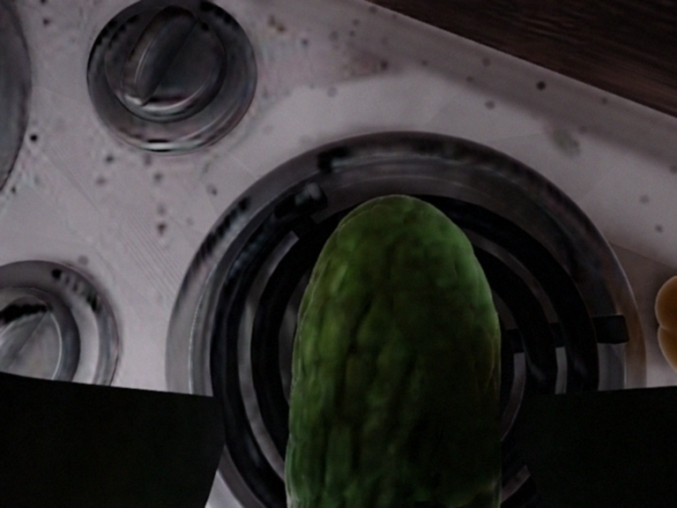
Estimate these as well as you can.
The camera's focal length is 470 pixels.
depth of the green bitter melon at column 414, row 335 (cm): 7.7
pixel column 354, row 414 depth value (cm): 7.6
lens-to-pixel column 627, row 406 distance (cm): 6.4
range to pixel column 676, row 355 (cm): 11.8
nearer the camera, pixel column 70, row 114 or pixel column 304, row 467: pixel column 304, row 467
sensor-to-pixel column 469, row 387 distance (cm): 7.7
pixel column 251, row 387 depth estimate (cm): 13.1
